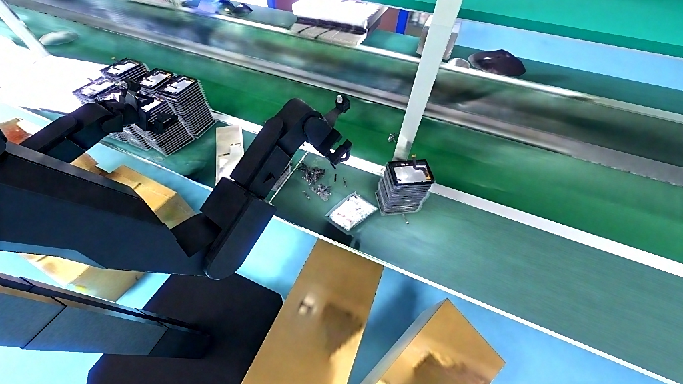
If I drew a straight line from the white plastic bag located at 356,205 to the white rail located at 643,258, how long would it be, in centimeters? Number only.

91.4

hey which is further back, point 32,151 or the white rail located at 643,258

white rail located at 643,258

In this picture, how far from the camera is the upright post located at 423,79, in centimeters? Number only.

58.4

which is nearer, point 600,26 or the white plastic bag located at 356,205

point 600,26

